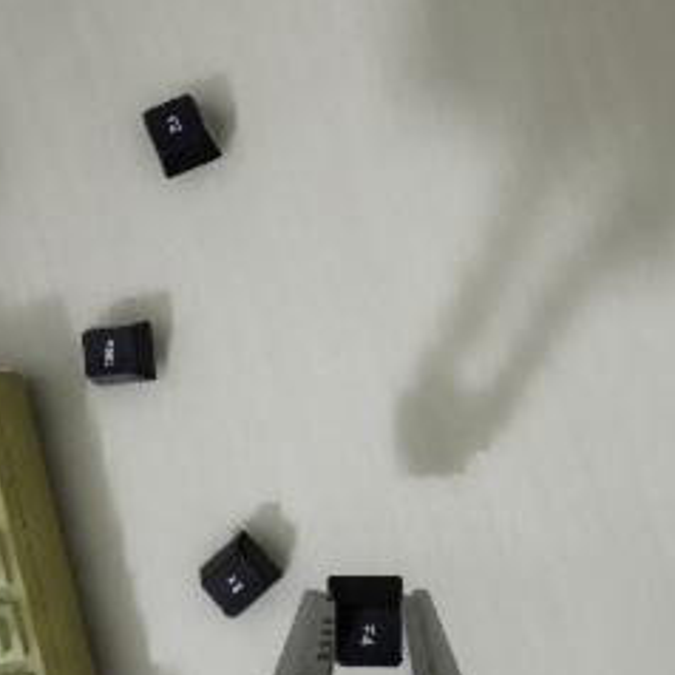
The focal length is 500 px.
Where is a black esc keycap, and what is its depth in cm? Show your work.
Position in the image: (112, 347)
Edges: (115, 323), (122, 385)
Size in the image = √((122 − 115)² + (385 − 323)²) = 62 px
Physical size ≈ 1.7 cm
Distance from the camera = focal length × physical size ÷ size in the image = 500 × 1.7 ÷ 62 = 13.7 cm
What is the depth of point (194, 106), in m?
0.14
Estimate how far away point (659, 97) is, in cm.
15.2
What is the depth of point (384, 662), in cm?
11.0
